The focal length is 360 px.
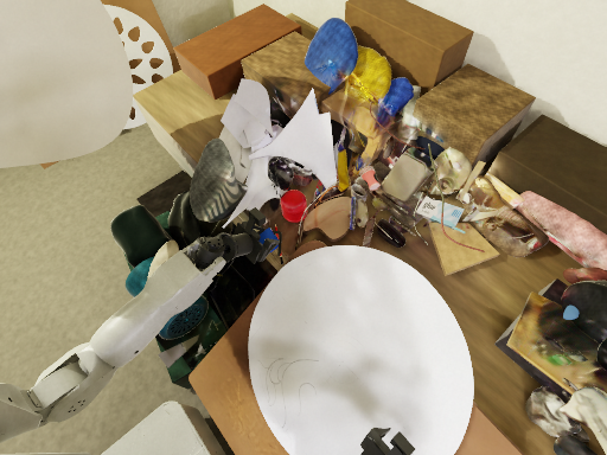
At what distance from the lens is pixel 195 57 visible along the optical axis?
59.25 inches

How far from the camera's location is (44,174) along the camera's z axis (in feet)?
6.682

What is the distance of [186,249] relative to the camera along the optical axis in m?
0.864

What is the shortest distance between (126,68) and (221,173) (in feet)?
1.723

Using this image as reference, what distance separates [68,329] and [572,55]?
2.106 meters

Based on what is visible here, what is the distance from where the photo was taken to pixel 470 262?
3.472 feet

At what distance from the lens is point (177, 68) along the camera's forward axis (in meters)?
2.238

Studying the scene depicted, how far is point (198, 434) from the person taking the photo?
3.607 ft

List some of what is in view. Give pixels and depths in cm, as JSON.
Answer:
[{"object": "crumpled rag", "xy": [558, 425], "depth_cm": 80.7}, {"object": "large white paper offcut", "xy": [300, 133], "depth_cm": 121.9}, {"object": "brown drawing board", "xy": [225, 392], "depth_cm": 116.4}]

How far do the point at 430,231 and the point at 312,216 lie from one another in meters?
0.378

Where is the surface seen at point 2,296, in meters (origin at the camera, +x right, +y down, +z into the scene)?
(-1.385, 0.320, 1.650)

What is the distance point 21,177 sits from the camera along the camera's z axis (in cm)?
203.7

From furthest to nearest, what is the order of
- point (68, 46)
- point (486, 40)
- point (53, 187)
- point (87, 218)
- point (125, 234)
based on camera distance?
point (53, 187) > point (87, 218) > point (125, 234) > point (486, 40) > point (68, 46)

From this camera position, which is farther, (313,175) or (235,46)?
(235,46)

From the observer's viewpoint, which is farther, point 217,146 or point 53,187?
point 53,187

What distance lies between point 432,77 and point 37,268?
1924 millimetres

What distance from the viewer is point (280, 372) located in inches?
42.01

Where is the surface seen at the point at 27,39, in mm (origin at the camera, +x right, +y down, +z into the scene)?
(-741, -505, 962)
